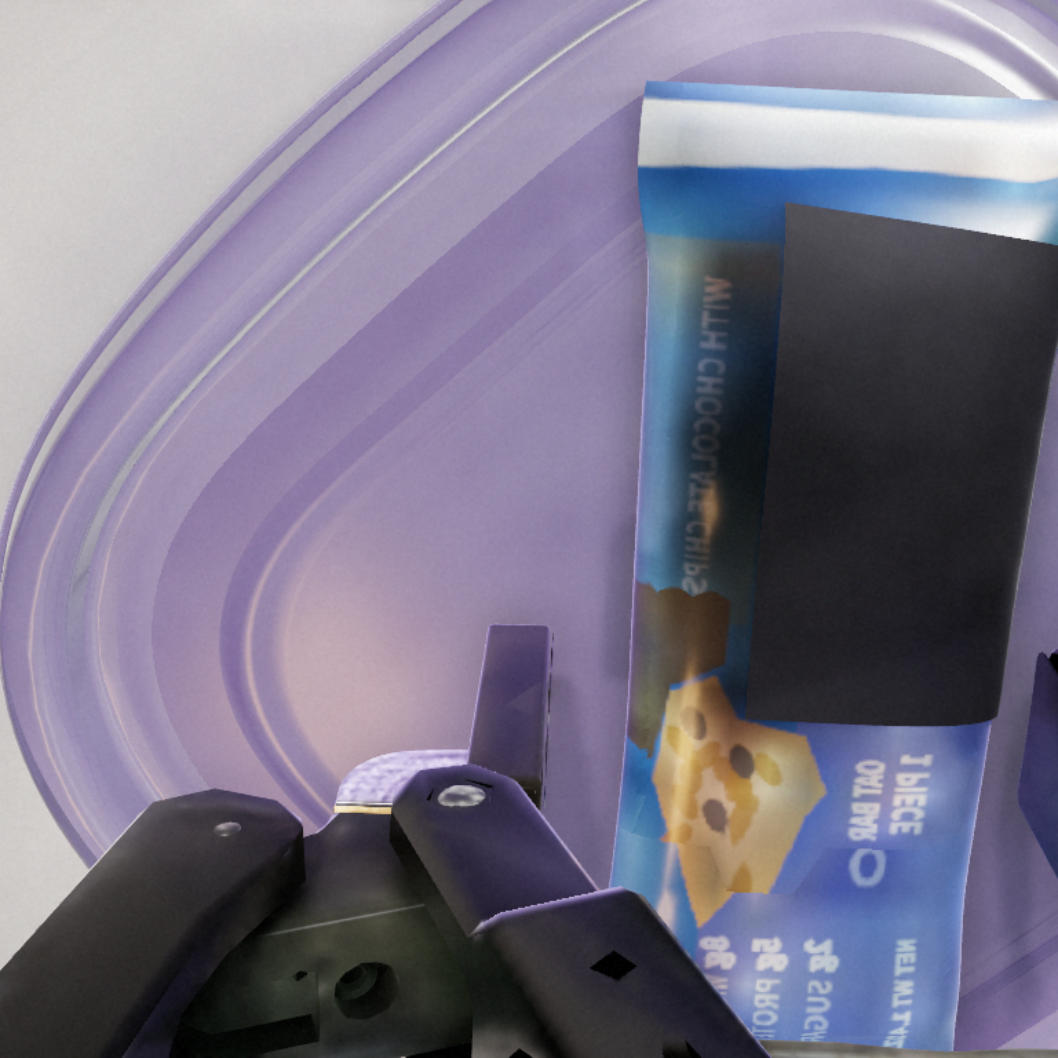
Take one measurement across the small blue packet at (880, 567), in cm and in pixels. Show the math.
Physical size: about 4.4 cm
Edges: (635, 552), (1019, 576)
Size in pixels = sqrt((1019 - 635)^2 + (576 - 552)^2) = 385 px
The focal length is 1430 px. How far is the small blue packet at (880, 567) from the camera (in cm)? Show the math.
Depth = focal length * physical size / size in pixels = 1430 * 4.4 / 385 = 16.3 cm
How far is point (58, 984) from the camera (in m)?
0.09
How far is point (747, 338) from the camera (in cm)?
15.0
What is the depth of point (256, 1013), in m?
0.12
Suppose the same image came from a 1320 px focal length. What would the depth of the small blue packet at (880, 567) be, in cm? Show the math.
Depth = focal length * physical size / size in pixels = 1320 * 4.4 / 385 = 15.1 cm
